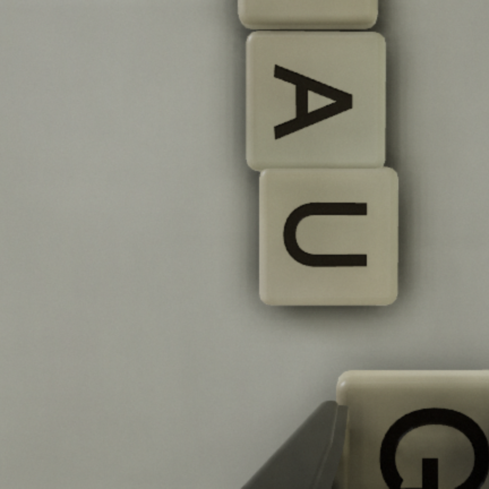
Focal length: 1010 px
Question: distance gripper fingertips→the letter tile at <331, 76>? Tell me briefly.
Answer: About 53 millimeters from the letter tile at <331, 76>.

